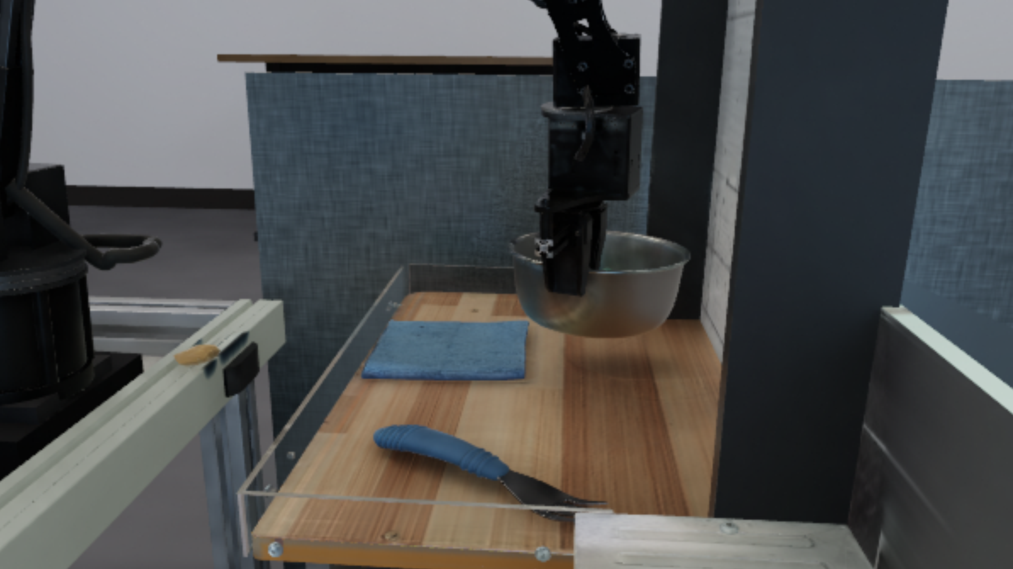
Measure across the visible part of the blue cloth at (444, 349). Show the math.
Physical span ≈ 10.7 cm
Edge pixels: (373, 349), (525, 351)
Span in the image = √((525 − 373)² + (351 − 349)²) = 152 px
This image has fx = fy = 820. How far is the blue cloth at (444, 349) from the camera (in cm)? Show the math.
Distance from the camera = focal length × physical span ÷ span in the image = 820 × 10.7 ÷ 152 = 57.7 cm
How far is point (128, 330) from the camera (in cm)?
70.9
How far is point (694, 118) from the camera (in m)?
0.616
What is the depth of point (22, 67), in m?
0.451
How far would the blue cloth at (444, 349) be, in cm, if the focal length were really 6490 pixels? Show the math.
Distance from the camera = focal length × physical span ÷ span in the image = 6490 × 10.7 ÷ 152 = 456.9 cm
